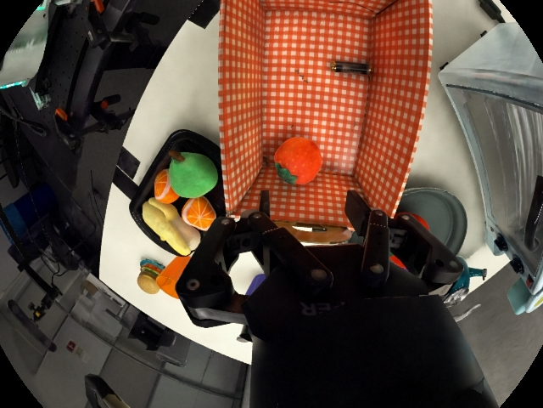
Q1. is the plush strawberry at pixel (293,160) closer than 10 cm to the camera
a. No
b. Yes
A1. a

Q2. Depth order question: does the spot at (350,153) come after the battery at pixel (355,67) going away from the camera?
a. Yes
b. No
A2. a

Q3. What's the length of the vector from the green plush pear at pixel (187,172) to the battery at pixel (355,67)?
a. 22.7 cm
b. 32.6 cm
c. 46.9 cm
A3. a

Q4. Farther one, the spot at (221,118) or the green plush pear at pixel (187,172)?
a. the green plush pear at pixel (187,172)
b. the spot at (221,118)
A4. a

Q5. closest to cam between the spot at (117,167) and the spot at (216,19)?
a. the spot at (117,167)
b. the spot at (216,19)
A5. b

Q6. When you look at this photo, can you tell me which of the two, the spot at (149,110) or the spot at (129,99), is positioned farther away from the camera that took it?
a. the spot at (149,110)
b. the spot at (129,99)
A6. b

